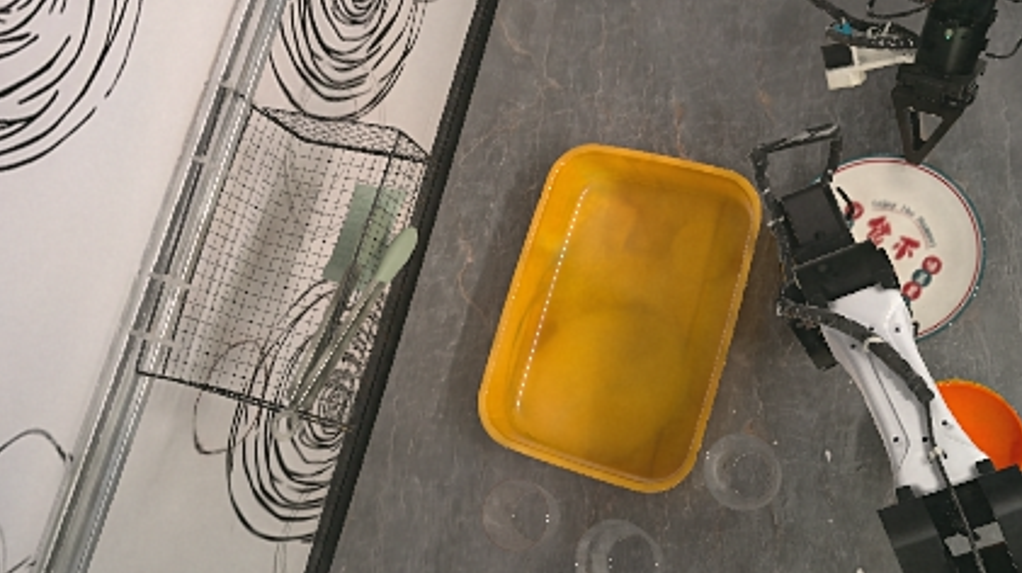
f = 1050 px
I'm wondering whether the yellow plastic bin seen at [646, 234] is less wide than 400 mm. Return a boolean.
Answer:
true
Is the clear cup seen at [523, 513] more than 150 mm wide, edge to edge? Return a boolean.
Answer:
false
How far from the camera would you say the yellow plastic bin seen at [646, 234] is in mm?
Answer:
The depth is 1214 mm.
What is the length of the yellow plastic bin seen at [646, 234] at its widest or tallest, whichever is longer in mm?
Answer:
around 357 mm
